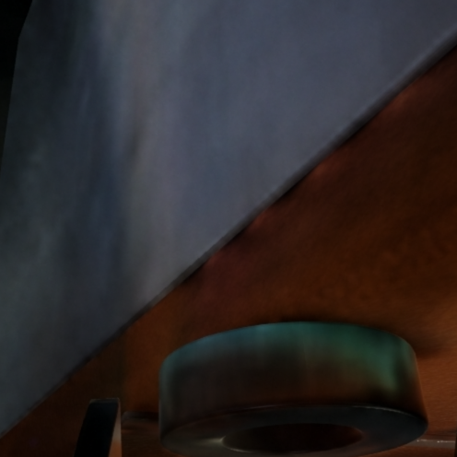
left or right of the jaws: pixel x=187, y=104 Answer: left
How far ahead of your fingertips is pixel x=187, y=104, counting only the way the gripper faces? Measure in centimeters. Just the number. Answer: 7
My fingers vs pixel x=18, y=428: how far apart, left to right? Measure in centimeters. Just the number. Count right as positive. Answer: -11
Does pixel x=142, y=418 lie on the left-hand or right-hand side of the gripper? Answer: left
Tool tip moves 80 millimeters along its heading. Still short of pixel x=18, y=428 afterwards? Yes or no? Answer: yes
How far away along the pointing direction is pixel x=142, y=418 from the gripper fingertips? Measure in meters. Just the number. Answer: 0.03
